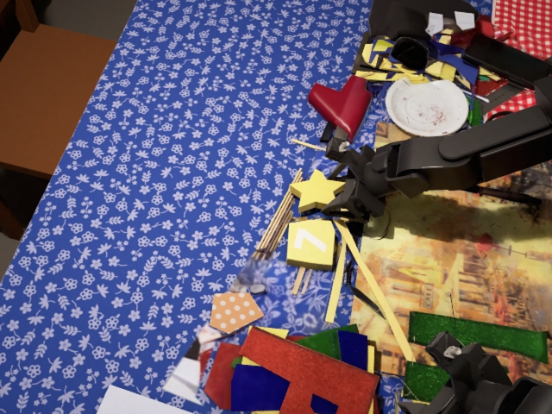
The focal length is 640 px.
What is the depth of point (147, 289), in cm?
99.4
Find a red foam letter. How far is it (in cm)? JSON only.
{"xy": [305, 361], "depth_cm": 92.0}
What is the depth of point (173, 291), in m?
0.993
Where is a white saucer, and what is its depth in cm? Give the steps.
Position in the image: (443, 99)
Edge pixels: (385, 105), (469, 110)
Size in pixels = √((469 − 385)² + (110 − 105)²) = 84 px
Real size ≈ 15.3 cm
Depth = focal length × real size ÷ size in pixels = 640 × 15.3 ÷ 84 = 116.6 cm
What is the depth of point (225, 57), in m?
1.242
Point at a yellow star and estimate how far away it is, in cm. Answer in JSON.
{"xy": [312, 189], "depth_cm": 106.2}
